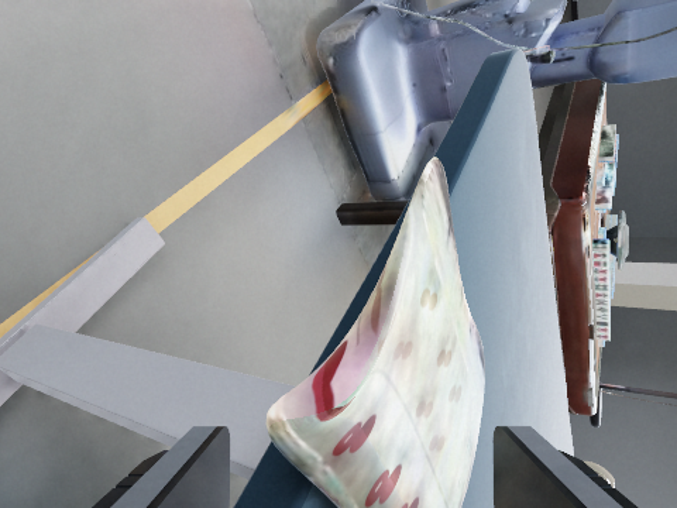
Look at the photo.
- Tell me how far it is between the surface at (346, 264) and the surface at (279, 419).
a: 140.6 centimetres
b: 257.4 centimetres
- a
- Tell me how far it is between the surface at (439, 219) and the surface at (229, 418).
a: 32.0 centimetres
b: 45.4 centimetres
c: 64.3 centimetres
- a
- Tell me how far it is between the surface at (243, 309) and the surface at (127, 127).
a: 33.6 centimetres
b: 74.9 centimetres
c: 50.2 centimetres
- c
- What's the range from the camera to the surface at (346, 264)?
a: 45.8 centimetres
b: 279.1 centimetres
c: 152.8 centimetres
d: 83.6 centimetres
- c
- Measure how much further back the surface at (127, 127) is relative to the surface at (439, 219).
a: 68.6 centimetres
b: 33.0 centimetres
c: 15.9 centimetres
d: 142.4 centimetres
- a
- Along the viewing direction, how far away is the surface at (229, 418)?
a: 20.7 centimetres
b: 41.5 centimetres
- b
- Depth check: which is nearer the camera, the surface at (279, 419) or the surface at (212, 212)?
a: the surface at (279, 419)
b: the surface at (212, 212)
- a
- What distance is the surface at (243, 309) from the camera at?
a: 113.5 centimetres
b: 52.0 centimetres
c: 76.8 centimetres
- a
